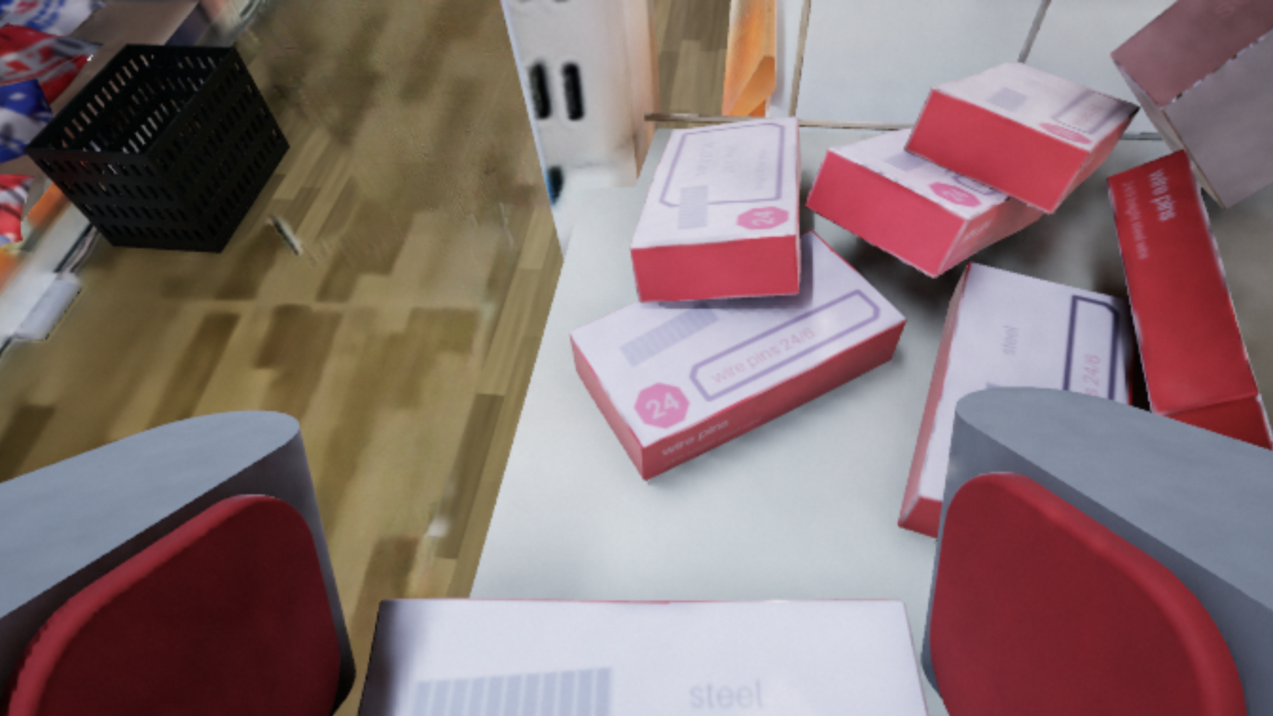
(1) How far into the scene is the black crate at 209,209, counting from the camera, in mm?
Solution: ~1553 mm
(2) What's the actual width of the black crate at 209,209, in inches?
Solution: ~19.7 in
